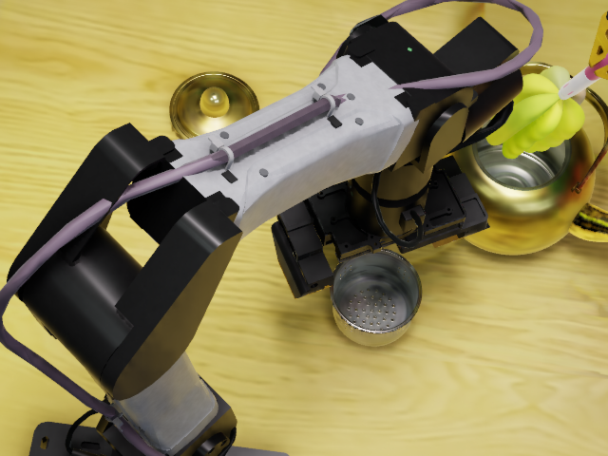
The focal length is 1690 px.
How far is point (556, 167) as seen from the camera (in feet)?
4.671

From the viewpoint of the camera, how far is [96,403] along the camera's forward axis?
106.7 cm

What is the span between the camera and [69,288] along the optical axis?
3.013 feet

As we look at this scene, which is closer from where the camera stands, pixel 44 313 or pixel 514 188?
pixel 44 313

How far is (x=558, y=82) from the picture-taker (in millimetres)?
1211

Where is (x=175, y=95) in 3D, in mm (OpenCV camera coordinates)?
(-110, -113, 1440)

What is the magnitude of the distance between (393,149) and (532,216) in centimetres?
32.5

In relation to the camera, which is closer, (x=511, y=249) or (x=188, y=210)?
(x=188, y=210)

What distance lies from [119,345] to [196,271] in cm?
6.3

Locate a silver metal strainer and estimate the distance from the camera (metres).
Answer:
(386, 264), 1.360 metres

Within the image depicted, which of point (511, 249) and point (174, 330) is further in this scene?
point (511, 249)

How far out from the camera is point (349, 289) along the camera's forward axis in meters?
1.373

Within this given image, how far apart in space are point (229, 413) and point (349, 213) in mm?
165

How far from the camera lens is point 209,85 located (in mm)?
1440

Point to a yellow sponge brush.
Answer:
[544, 126]

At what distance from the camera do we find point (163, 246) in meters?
0.890

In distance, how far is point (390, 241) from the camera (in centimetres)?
120.4

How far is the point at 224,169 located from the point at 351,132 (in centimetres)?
9.8

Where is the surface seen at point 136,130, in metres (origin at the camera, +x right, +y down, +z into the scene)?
(-0.091, -0.053, 0.915)
